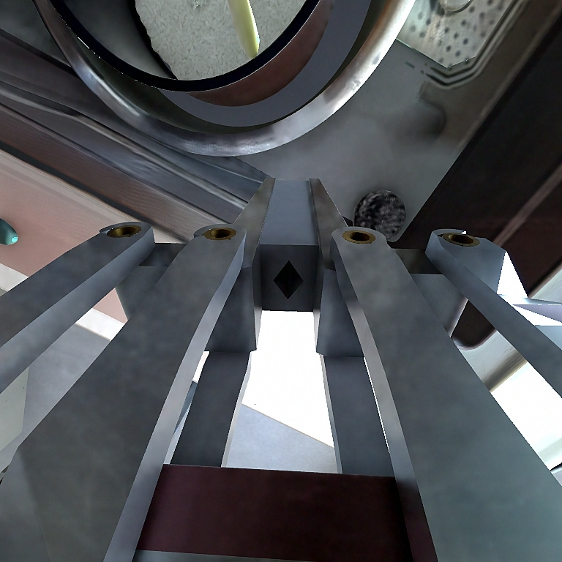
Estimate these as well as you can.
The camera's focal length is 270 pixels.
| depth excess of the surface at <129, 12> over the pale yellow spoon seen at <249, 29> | 4.2 inches |
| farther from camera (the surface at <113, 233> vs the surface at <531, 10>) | the surface at <531, 10> |
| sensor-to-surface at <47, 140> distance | 6.7 inches |
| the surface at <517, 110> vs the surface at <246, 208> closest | the surface at <246, 208> |
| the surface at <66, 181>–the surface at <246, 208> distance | 6.4 inches |
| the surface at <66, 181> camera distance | 6.8 inches |
